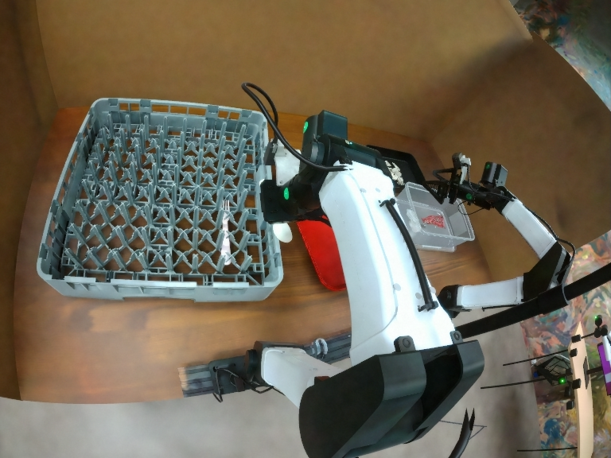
If you stretched a string from the point at (x=441, y=35) straight to the point at (x=409, y=387), how long would it be? Use a full sentence. The distance separating the point at (x=441, y=35) and the point at (x=409, y=387) is roughly 1.014 m.
How far off is the gray dishwasher rack at (x=240, y=291) from whoever took this picture? Use a full sentence. The camera is separated from the gray dishwasher rack at (x=240, y=291) by 0.520 m.
How much deeper does the point at (x=476, y=247) sit in the image than the point at (x=409, y=387)? Use a full sentence. Along the optical axis, the point at (x=476, y=247) lies beyond the point at (x=409, y=387) by 0.916 m.
The point at (x=546, y=210) — depth? Use a full sentence. The distance between the camera and the point at (x=546, y=210) comes out to 0.765 m.
How far into the scene is the point at (x=526, y=108), counting from the camera? Use a full sentence. Relative to the camera, the point at (x=526, y=108) sits at a depth of 0.784 m.
Is the point at (x=271, y=247) less than 0.3 m out from the lens? Answer yes or no. No
